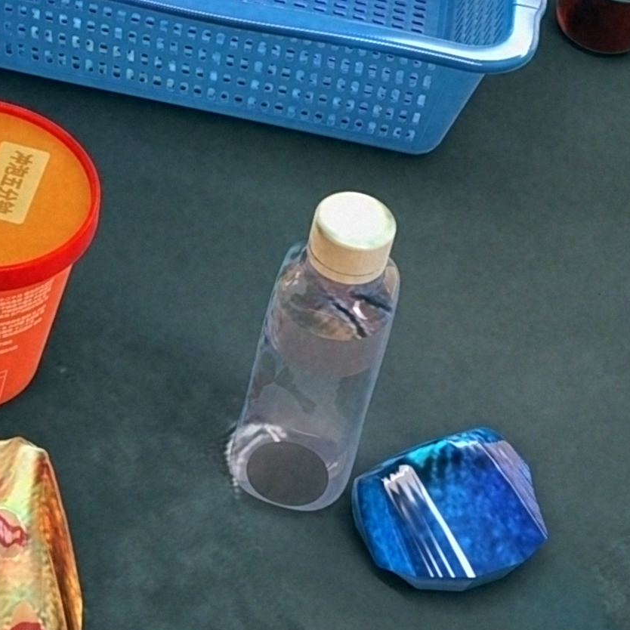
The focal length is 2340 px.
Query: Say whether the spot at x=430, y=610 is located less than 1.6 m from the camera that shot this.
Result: yes
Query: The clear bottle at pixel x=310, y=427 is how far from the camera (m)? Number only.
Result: 1.09
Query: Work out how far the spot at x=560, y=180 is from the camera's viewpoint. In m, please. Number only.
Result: 1.35
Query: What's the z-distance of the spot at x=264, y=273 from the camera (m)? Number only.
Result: 1.26
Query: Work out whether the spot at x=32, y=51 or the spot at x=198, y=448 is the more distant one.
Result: spot at x=32, y=51
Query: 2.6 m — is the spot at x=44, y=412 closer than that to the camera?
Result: yes
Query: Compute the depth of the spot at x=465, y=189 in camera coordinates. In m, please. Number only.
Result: 1.33
